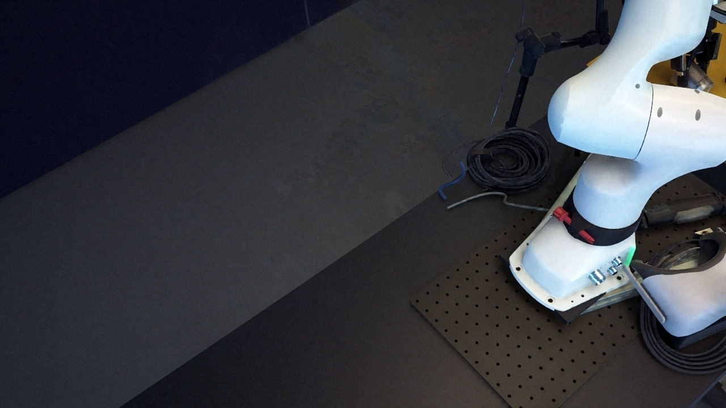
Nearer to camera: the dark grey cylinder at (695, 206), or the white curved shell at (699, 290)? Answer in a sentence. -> Out of the dark grey cylinder at (695, 206) and the white curved shell at (699, 290), closest to the camera is the white curved shell.
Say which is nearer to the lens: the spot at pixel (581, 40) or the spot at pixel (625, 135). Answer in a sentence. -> Comparing the spot at pixel (581, 40) with the spot at pixel (625, 135), the nearer to the camera is the spot at pixel (625, 135).
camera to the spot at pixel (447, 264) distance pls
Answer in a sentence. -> From the viewpoint of this photo, the spot at pixel (447, 264) is 1244mm away.
